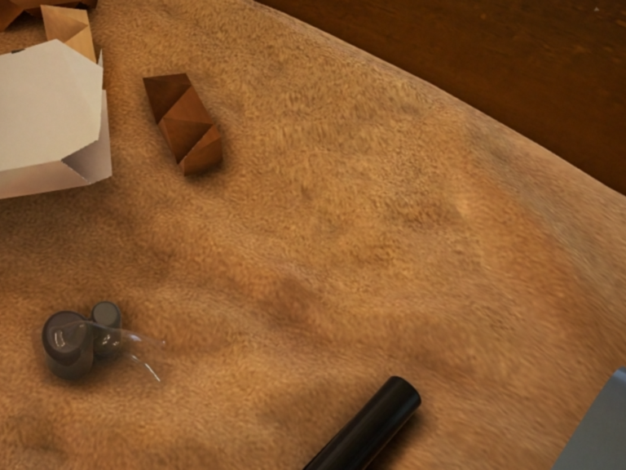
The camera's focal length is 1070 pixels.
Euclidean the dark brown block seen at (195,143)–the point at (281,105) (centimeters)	5.3
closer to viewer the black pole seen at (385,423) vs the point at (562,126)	black pole seen at (385,423)
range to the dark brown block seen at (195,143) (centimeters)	52.5
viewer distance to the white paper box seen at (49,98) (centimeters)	46.0
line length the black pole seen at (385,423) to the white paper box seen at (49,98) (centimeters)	19.7
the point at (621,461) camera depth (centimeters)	34.9
